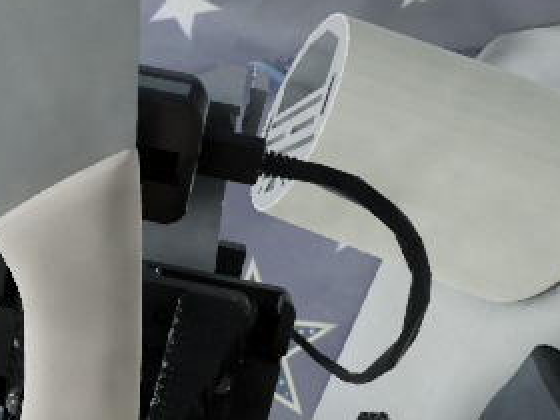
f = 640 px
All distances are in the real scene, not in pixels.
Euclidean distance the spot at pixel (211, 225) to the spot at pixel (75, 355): 116 mm
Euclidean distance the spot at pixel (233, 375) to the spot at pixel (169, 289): 32 mm
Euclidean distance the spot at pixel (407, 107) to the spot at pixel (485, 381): 223 mm
